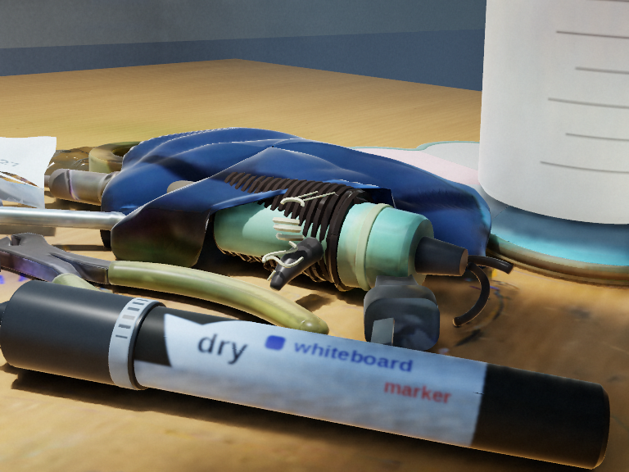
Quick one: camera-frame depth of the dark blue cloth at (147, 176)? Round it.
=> 27 centimeters
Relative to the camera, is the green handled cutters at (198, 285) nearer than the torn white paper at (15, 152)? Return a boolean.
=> true
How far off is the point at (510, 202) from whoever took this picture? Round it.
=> 33 centimeters
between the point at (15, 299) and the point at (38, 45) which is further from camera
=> the point at (38, 45)
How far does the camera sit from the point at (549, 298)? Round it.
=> 25 centimeters
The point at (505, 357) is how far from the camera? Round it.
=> 21 centimeters
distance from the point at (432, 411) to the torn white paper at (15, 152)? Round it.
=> 19 centimeters
